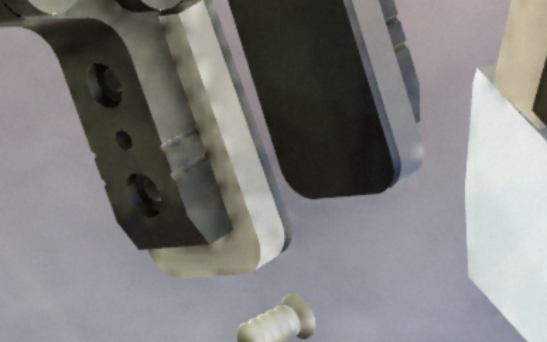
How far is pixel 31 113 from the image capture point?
25.84 inches

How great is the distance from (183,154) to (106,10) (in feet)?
0.07

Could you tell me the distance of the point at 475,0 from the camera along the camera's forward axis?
70.1 centimetres

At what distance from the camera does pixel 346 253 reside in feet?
2.10

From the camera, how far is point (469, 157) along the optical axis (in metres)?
0.58

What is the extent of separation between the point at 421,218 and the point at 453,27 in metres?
0.05

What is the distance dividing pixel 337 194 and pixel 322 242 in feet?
0.08

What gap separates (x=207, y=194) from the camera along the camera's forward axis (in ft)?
1.94

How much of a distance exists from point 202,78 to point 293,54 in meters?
0.03

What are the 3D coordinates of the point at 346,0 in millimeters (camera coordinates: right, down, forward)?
(10, -23, 605)

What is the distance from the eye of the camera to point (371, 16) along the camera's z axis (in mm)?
608

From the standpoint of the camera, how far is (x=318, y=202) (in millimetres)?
650

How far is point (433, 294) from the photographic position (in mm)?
636

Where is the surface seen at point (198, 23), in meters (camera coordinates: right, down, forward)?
(-0.010, -0.020, 0.585)
